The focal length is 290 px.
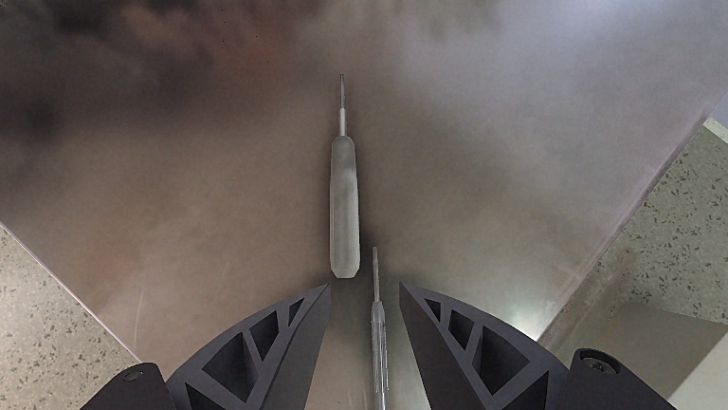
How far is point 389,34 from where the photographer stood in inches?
6.09

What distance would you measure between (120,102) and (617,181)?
10.06 inches

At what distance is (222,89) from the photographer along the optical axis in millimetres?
150

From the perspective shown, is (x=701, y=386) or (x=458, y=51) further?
(x=701, y=386)

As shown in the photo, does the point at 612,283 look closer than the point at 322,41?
No

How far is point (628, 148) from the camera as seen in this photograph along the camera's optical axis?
14.7 centimetres

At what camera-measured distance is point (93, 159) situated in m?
0.145

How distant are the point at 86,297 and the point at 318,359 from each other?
0.373 ft

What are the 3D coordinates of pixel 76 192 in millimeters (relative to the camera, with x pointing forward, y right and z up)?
(143, -142, 6)

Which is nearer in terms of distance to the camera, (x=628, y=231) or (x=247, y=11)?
(x=247, y=11)

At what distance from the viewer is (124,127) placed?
0.483 ft

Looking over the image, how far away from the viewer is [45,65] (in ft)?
0.497

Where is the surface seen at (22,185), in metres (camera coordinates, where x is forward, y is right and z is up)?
(0.143, -0.169, 0.010)

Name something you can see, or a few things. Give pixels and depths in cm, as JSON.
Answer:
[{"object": "grey screwdriver", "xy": [340, 190], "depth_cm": 13.1}, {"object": "silver screwdriver", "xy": [380, 363], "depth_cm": 12.7}]

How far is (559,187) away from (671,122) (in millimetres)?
69

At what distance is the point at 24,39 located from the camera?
0.153 meters

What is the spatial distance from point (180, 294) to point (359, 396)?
0.096 m

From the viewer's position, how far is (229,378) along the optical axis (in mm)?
72
